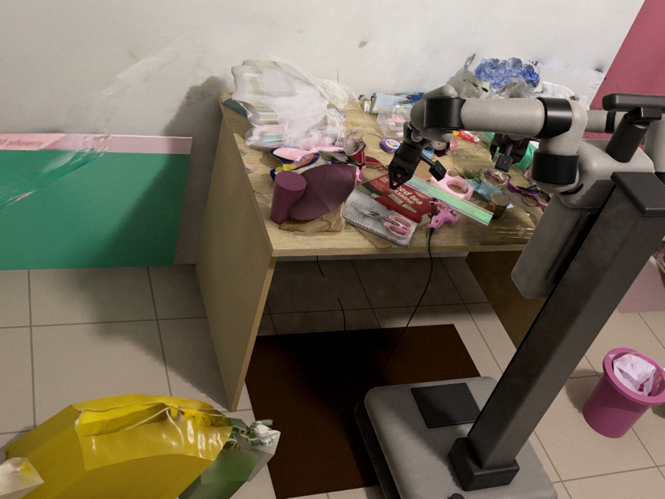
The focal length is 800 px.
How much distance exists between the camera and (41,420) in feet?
7.580

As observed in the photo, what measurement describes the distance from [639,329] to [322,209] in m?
1.876

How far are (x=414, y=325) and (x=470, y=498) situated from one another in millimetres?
857

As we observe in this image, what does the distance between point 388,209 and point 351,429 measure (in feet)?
2.549

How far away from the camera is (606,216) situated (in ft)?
5.629

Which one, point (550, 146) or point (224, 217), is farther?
point (224, 217)

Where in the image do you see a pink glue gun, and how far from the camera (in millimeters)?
[438,217], 2209 millimeters

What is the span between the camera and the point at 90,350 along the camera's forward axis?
2.539 m

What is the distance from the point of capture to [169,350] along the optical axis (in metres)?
2.616

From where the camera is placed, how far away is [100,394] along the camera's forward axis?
2427mm

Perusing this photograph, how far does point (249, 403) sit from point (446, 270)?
1.117 metres

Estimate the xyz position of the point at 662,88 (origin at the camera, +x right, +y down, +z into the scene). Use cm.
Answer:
(125.8, -61.4, 304.7)

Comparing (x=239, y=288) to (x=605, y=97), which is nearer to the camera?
(x=605, y=97)

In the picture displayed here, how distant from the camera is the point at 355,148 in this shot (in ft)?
6.717

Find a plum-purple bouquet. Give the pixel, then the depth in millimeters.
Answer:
(319, 194), 2004 millimeters

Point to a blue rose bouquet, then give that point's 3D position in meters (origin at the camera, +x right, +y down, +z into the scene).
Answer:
(499, 75), at (0.537, -0.560, 2.565)

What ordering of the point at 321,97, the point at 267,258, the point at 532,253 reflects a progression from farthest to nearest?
the point at 321,97 → the point at 267,258 → the point at 532,253

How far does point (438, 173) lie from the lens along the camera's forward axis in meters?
2.066

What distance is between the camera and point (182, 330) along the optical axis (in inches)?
106.05

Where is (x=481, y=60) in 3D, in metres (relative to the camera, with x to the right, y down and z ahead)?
(0.480, -0.607, 2.570)
